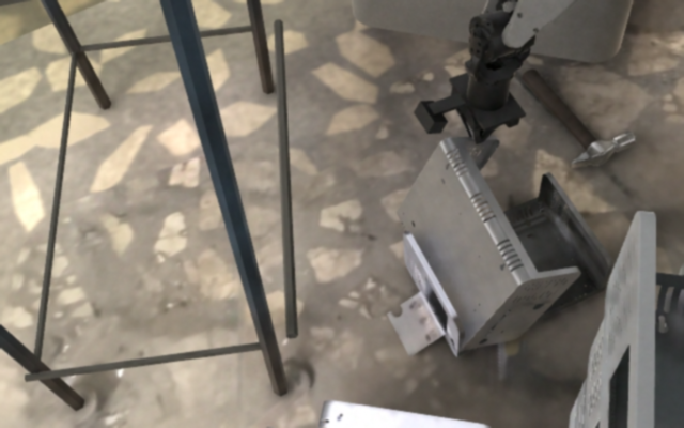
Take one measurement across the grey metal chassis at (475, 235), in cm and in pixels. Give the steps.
Real span ≈ 28.6 cm
Endpoints: (428, 159), (531, 325)
Apparent span = sqrt((531 - 428)^2 + (325 - 159)^2) = 195 px
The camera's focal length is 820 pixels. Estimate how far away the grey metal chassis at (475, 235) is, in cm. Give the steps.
Distance = focal length * real span / apparent span = 820 * 28.6 / 195 = 120.3 cm
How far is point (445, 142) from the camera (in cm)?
120.4
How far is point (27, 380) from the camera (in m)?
1.13
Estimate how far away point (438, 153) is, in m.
1.21
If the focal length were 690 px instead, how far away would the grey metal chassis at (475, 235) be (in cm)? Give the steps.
Distance = focal length * real span / apparent span = 690 * 28.6 / 195 = 101.2 cm
